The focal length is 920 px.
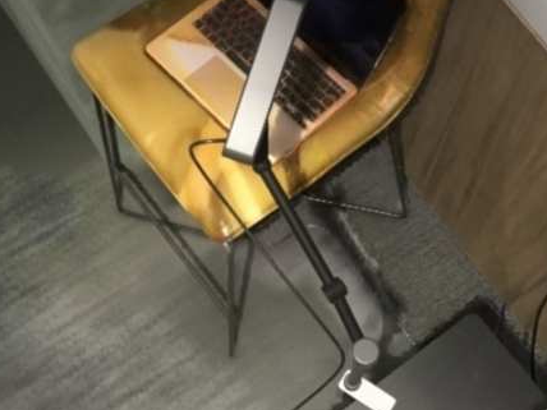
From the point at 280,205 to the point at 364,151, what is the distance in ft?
4.406

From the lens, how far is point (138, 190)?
2297mm

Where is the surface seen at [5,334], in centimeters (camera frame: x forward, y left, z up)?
(217.8, 63.2, -30.5)

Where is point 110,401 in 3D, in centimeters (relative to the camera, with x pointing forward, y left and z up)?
(212.1, 37.6, -45.5)

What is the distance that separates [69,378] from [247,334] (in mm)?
425

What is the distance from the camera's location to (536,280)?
194.8 cm

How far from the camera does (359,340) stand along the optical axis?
3.322 ft

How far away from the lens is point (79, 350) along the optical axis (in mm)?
2163

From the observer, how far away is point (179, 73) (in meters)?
1.548

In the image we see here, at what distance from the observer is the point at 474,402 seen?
3.930 ft

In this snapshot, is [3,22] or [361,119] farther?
[3,22]

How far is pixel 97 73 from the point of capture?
155.8 centimetres

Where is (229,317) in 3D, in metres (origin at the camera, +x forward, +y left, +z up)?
(1.858, 0.089, -0.228)

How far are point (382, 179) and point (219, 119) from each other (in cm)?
86.5

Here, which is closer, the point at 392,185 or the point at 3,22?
the point at 392,185

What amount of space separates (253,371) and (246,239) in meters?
0.324

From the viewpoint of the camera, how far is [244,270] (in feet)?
7.299

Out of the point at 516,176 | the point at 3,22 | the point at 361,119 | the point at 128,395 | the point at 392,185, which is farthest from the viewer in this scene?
the point at 3,22

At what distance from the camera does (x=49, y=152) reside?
7.660 ft

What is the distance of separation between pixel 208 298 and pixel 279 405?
30.6 centimetres

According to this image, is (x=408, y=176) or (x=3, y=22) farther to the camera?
(x=3, y=22)

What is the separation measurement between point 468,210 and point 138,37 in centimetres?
88.0

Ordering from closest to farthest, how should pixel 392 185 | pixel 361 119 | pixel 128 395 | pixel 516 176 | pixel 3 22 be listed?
pixel 361 119
pixel 516 176
pixel 128 395
pixel 392 185
pixel 3 22
